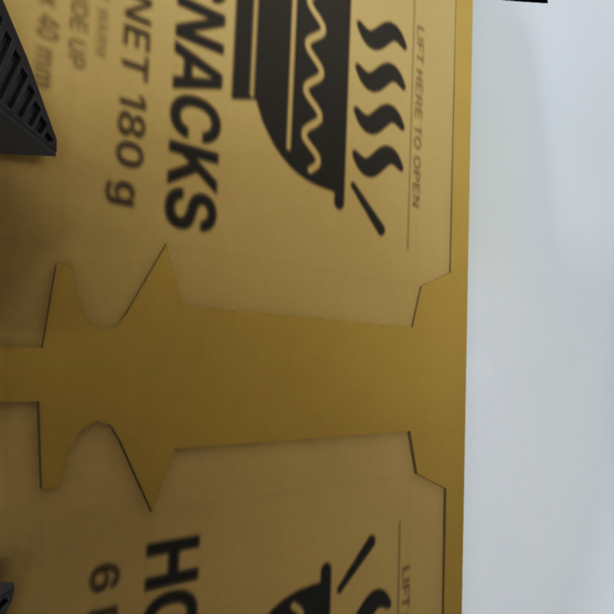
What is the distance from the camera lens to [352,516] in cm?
28.0

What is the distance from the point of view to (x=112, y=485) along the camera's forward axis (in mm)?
207

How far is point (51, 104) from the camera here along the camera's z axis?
0.647 ft

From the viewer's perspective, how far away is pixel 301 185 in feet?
0.871

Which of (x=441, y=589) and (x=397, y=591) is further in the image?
(x=441, y=589)

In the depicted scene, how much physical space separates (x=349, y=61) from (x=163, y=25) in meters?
0.091

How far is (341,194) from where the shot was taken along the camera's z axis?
281 mm

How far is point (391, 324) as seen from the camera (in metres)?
0.301

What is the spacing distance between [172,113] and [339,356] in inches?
4.49

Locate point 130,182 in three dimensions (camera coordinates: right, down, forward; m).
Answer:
(-0.056, -0.039, 0.214)

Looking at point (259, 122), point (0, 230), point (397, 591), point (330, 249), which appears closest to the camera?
point (0, 230)

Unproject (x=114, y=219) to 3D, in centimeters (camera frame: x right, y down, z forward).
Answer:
(-6.0, -2.7, 21.0)

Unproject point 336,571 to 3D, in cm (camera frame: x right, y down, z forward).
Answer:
(1.2, 10.6, 27.2)

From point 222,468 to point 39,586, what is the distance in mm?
68

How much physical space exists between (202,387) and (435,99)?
7.42 inches

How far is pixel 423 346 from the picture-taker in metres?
0.315

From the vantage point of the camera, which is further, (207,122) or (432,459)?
(432,459)

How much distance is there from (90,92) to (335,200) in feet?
0.356

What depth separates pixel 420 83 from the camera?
0.321 m

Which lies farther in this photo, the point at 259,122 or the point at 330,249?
the point at 330,249

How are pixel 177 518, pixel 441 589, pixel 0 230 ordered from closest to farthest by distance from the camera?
pixel 0 230
pixel 177 518
pixel 441 589

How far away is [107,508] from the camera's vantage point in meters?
0.206
